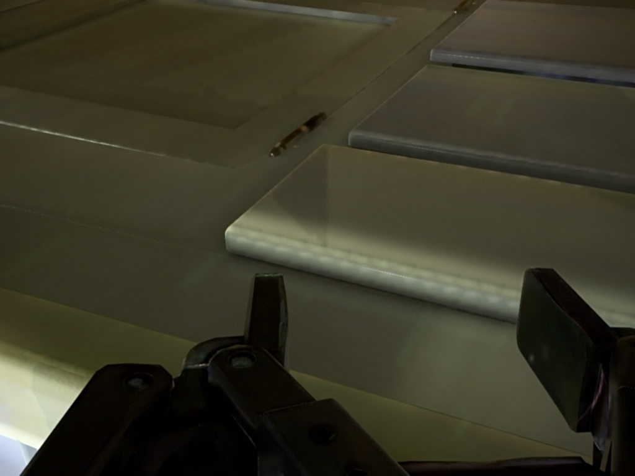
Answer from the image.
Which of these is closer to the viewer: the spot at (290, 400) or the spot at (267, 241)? the spot at (290, 400)
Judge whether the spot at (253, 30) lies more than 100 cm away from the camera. no
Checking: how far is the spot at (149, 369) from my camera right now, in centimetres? approximately 12.4 cm
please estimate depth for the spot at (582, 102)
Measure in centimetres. approximately 45.6 cm
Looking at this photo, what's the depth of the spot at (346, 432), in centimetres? approximately 9.8 cm
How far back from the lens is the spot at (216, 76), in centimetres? approximately 56.6 cm
